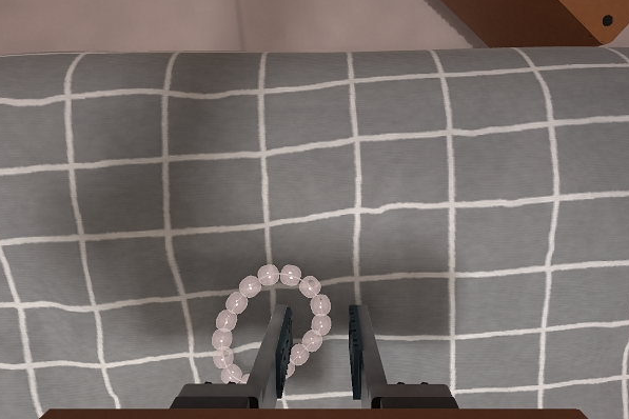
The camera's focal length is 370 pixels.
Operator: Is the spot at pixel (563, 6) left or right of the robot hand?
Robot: Right.
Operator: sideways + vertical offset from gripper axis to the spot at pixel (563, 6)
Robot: Right 10.4 inches / up 9.3 inches.
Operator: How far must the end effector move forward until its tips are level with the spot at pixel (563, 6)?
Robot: Approximately 10.7 inches.
